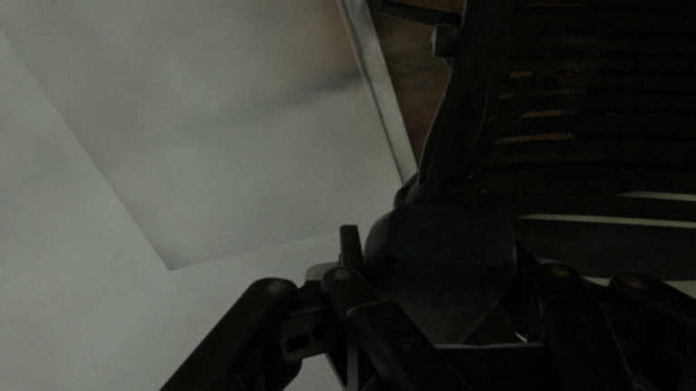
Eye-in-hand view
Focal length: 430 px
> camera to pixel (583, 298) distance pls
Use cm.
11.0cm
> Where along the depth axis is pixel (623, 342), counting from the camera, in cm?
11.9cm
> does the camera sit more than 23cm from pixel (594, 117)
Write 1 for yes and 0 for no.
1
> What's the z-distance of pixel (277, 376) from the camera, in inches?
4.6in
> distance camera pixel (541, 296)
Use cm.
11.3cm
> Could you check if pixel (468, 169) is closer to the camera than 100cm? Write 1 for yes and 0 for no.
1
